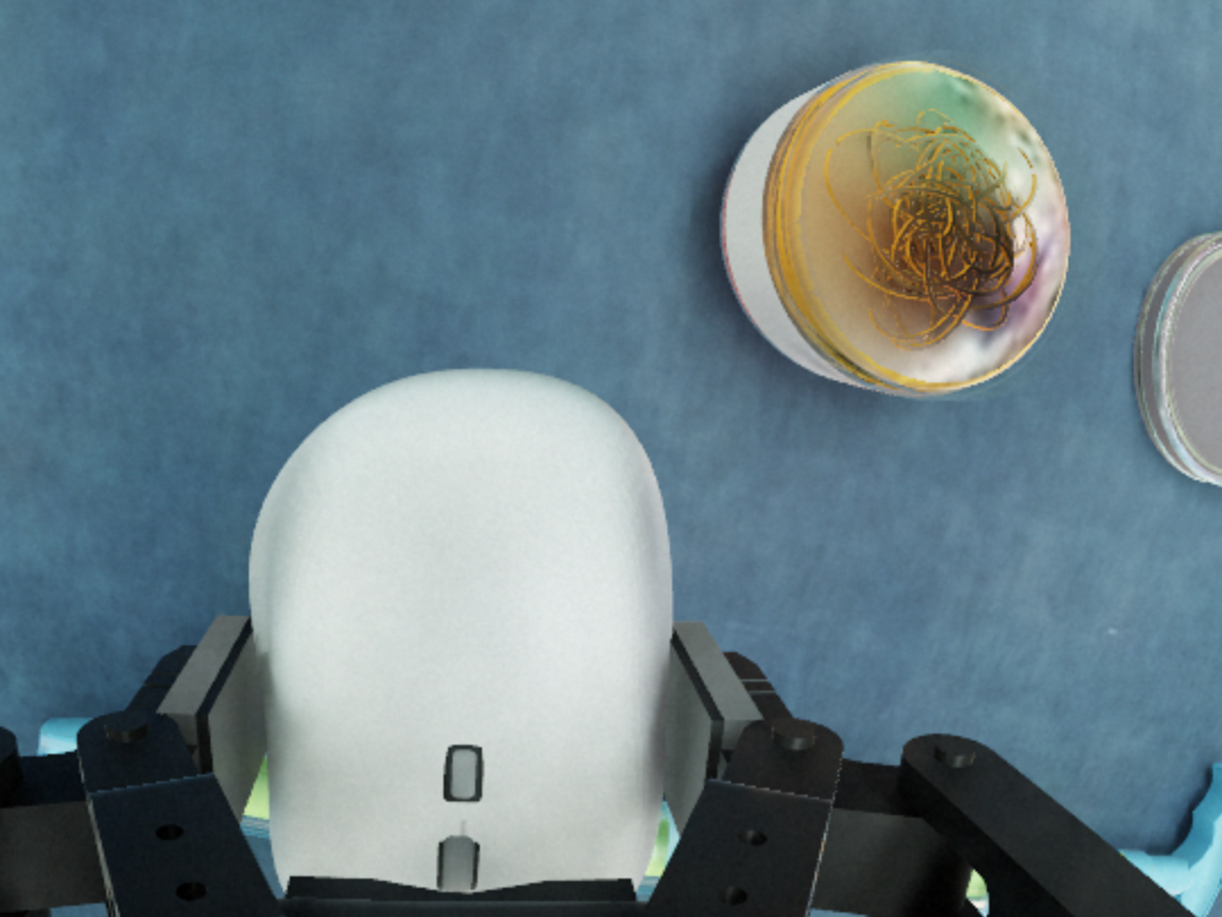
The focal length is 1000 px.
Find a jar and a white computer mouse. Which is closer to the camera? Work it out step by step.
Jar: pixel (906, 229), depth: about 19.7 cm
White computer mouse: pixel (517, 601), depth: about 11.8 cm
Compare the depths: 11.8 < 19.7
Answer: white computer mouse
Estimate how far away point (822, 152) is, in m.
0.197
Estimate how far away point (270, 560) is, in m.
0.130
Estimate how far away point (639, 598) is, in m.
0.124
